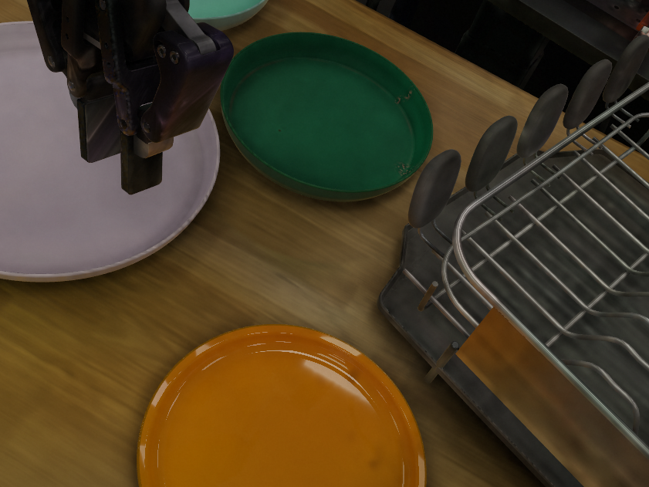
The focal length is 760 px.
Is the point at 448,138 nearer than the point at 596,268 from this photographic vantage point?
No

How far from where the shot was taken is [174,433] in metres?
0.46

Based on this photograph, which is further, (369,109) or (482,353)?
(369,109)

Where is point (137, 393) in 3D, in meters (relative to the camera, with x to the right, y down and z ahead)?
(-0.116, 0.094, 0.472)

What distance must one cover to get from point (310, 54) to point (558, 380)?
0.40 metres

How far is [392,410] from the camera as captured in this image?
0.50 m

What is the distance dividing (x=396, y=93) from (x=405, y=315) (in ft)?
0.80

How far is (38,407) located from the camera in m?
0.45

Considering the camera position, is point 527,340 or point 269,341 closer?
point 527,340

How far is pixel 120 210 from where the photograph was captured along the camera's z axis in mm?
546

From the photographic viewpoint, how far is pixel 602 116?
0.55 meters

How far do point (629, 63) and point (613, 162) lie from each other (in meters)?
0.08

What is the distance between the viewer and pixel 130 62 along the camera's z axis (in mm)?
362

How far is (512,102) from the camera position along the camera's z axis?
73.2 centimetres

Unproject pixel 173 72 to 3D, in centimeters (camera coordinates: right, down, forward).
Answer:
(-6.5, -7.3, 32.6)

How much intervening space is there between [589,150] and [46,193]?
403mm

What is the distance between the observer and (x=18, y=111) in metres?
0.58
